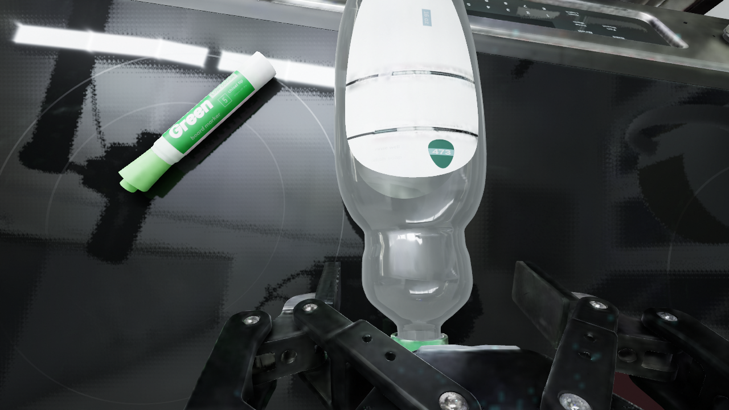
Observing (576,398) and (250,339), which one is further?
(250,339)

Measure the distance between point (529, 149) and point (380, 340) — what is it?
0.19m

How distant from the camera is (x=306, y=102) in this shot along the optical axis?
8.71 inches

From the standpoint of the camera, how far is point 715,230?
0.682 feet

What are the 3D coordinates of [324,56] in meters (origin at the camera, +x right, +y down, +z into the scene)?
(-0.029, -0.109, 0.229)

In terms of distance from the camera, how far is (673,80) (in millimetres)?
230

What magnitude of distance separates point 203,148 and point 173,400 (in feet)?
0.51

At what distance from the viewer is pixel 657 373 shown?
0.10 meters

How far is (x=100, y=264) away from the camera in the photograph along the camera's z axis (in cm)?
19.6

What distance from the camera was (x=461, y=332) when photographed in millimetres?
192

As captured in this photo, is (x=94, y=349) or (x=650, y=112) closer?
(x=94, y=349)

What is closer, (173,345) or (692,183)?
(173,345)

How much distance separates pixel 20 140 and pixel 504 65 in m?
0.34

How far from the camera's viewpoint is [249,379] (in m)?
0.08

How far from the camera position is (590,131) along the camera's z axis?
22.1cm

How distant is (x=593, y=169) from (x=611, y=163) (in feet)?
0.05

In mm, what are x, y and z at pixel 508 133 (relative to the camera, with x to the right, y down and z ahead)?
(101, -50, 219)

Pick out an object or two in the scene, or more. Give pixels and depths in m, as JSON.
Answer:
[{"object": "green marker", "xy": [176, 139], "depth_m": 0.195}, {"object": "clear bottle", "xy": [410, 222], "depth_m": 0.156}]
